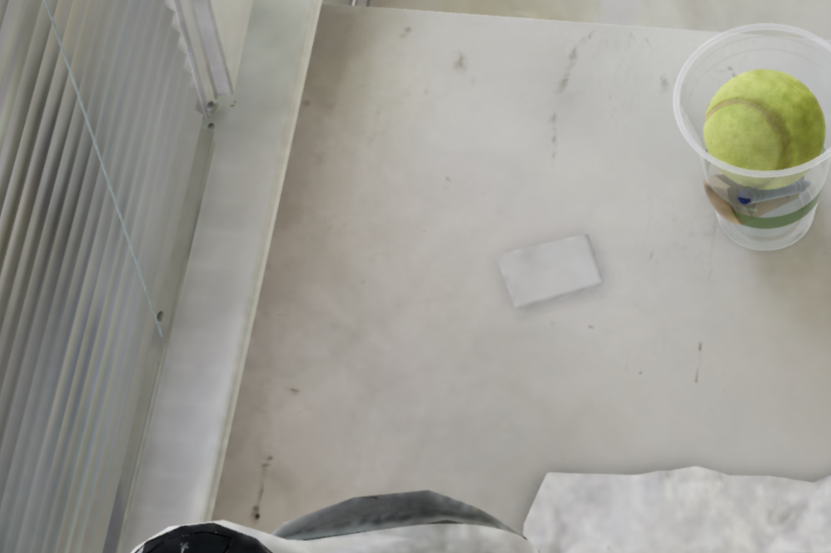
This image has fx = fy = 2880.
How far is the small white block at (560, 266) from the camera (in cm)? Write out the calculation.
Real size ≈ 5.1 cm
Edge pixels: (505, 282), (596, 256)
Size in the image = √((596 - 505)² + (282 - 256)²) = 95 px
Depth = focal length × real size / size in the image = 2880 × 5.1 / 95 = 154.6 cm
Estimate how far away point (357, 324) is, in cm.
157.0
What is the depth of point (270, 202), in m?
1.531
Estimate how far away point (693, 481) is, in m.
1.486
